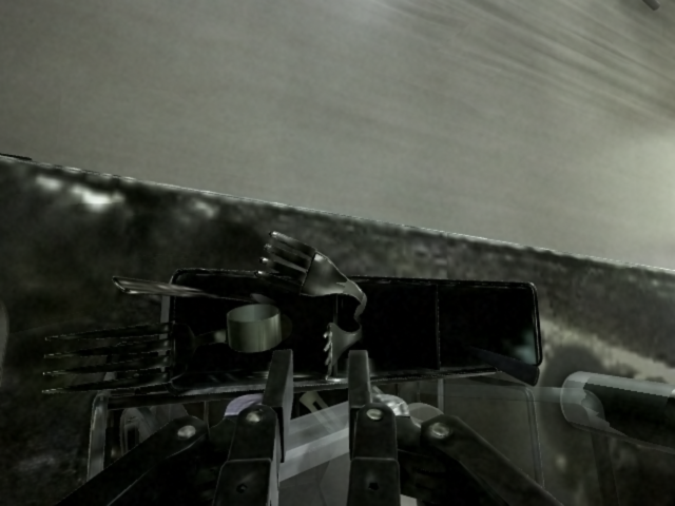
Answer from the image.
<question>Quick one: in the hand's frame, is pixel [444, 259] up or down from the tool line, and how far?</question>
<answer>Down: 5.5 cm</answer>
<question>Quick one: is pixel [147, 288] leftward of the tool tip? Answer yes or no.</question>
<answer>Yes</answer>
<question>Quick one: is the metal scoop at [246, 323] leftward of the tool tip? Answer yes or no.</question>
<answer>Yes</answer>
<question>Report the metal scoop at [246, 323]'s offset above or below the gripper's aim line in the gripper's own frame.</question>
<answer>Down: 1.4 cm</answer>
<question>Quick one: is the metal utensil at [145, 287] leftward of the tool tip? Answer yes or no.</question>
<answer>Yes</answer>
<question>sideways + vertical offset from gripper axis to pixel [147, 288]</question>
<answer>Left: 7.3 cm, up: 3.0 cm</answer>
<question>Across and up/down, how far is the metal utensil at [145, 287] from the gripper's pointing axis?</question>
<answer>Left: 7.4 cm, up: 3.0 cm</answer>
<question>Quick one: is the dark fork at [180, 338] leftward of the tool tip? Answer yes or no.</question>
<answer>Yes</answer>
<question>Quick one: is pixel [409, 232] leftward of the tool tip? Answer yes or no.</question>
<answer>No</answer>
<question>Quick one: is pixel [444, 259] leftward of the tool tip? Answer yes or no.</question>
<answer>No</answer>
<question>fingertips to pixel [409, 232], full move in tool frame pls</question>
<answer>Right: 8.6 cm, down: 2.0 cm, forward: 30.3 cm</answer>
